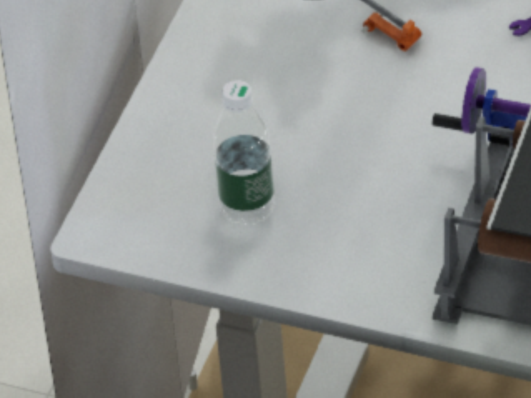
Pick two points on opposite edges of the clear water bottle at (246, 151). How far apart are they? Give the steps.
Actual size ~ 5.8 cm
Endpoints: (214, 155), (269, 149)
Apparent size = sqrt((269 - 214)**2 + (155 - 149)**2) = 55 px
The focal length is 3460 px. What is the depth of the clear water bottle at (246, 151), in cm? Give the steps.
Distance = focal length * actual size / apparent size = 3460 * 5.8 / 55 = 364.9 cm
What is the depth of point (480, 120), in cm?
358.2
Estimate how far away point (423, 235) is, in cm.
366.9
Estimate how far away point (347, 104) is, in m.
3.819
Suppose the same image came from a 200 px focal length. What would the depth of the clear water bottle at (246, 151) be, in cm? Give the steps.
Distance = focal length * actual size / apparent size = 200 * 5.8 / 55 = 21.1 cm
